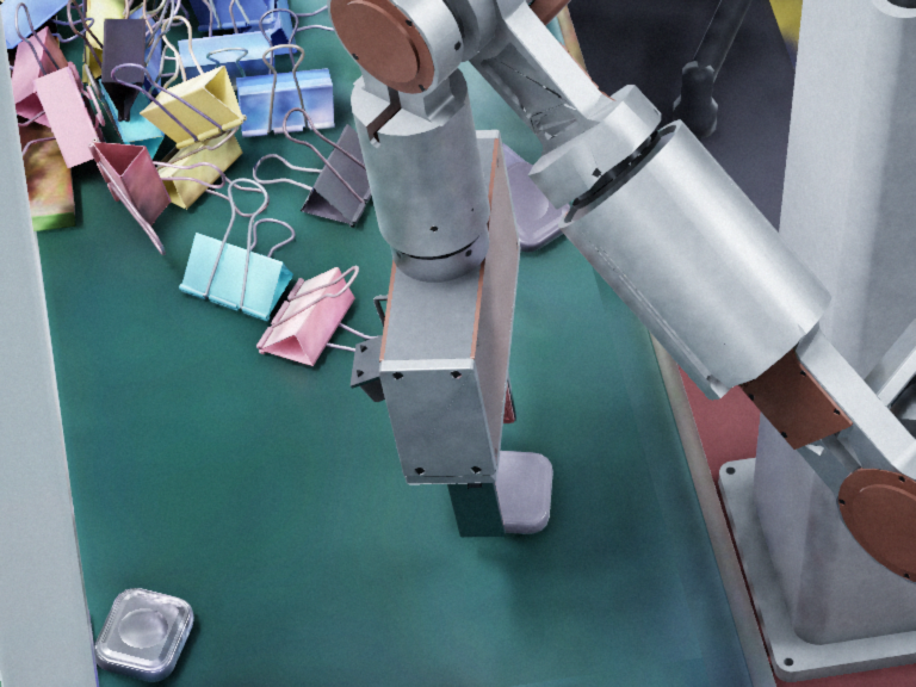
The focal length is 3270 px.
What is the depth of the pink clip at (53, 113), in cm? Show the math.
Real span ≈ 5.2 cm
Opposite edges: (39, 77), (74, 165)
Span in pixels = √((74 − 39)² + (165 − 77)²) = 95 px
Depth = focal length × real span ÷ span in pixels = 3270 × 5.2 ÷ 95 = 179.0 cm
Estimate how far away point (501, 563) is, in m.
1.637
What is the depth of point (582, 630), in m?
1.610
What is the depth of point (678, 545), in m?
1.644
